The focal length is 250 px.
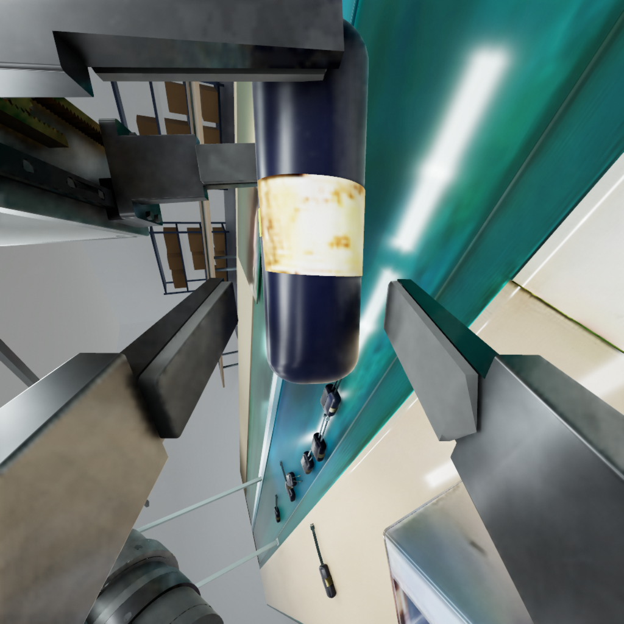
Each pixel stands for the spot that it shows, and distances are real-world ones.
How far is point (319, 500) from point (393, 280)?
0.911 meters

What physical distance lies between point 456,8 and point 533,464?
0.463 metres

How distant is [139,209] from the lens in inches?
4.34

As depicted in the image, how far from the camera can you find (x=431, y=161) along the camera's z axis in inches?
13.32

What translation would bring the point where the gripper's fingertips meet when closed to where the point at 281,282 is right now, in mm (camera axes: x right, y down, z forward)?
(-7, -4, -19)

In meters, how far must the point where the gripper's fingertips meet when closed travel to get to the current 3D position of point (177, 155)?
0.087

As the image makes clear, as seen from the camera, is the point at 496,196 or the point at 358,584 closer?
the point at 496,196

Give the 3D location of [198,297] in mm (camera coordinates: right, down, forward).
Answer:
(-29, -4, 63)

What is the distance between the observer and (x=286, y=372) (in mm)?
65

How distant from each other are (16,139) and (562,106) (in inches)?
13.93

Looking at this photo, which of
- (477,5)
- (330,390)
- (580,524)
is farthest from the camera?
(330,390)

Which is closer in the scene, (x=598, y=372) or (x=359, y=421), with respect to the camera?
(x=598, y=372)

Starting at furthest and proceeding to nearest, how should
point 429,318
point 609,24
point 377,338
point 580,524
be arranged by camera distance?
point 377,338, point 609,24, point 429,318, point 580,524

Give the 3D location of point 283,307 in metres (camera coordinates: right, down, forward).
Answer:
(-0.007, -0.001, 0.061)

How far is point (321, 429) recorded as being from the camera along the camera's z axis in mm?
799

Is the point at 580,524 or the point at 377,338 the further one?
the point at 377,338

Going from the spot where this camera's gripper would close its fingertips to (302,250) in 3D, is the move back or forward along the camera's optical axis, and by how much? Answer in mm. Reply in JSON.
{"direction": "back", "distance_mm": 23}

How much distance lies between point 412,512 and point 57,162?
417 mm

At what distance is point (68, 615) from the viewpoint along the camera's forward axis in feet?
0.090

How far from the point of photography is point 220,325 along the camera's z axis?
0.065 metres

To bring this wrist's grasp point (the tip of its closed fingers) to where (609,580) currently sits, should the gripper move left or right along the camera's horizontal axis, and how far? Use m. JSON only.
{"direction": "right", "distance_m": 0.027}

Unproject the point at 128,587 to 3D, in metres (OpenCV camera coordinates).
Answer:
(-0.119, 0.179, 0.162)

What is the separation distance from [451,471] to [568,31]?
49.6cm

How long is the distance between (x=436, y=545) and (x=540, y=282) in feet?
0.932

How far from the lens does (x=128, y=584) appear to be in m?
0.166

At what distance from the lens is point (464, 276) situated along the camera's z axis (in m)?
0.311

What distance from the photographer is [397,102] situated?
0.374 m
